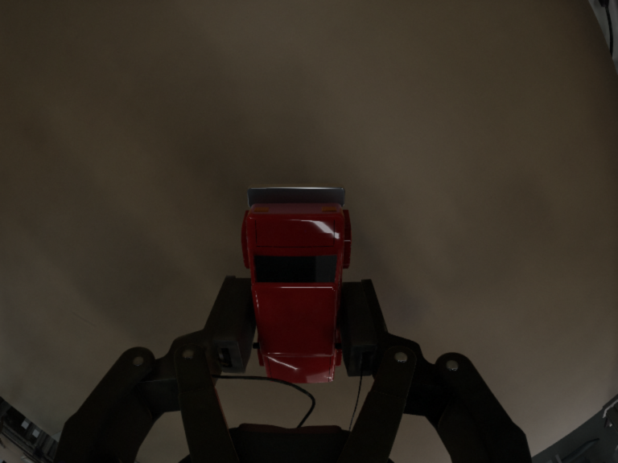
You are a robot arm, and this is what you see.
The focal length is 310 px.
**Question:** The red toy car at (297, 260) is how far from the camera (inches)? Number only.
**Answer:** 4.8

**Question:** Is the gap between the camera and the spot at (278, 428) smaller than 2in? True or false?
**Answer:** False

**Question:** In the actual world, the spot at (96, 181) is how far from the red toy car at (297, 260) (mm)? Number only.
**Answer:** 195

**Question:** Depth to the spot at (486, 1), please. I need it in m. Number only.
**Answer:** 0.154

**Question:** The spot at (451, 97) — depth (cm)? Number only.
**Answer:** 18.7

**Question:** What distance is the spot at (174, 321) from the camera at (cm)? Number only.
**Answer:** 26.6

